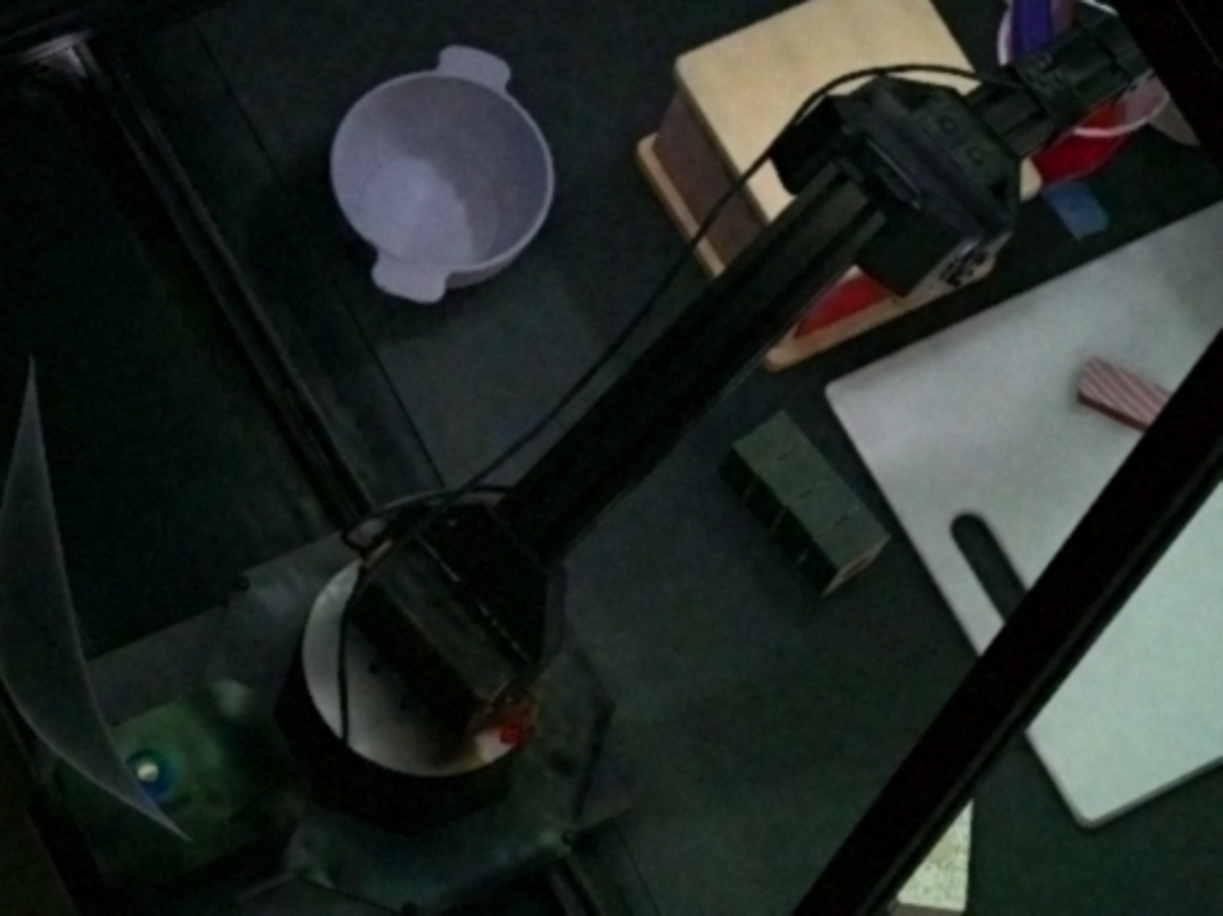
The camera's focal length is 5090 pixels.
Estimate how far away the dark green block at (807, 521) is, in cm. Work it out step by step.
True span ≈ 5.0 cm
Opposite edges: (780, 547), (847, 485)
Apparent span = √((847 − 780)² + (547 − 485)²) = 91 px
Depth = focal length × true span ÷ apparent span = 5090 × 5.0 ÷ 91 = 279.7 cm
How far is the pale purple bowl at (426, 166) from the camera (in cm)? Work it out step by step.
True span ≈ 12.2 cm
Opposite edges: (338, 227), (537, 127)
Apparent span = √((537 − 338)² + (227 − 127)²) = 223 px
Depth = focal length × true span ÷ apparent span = 5090 × 12.2 ÷ 223 = 278.5 cm
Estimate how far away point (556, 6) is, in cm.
281.1
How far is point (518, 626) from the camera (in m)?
2.46
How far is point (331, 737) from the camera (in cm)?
250.4
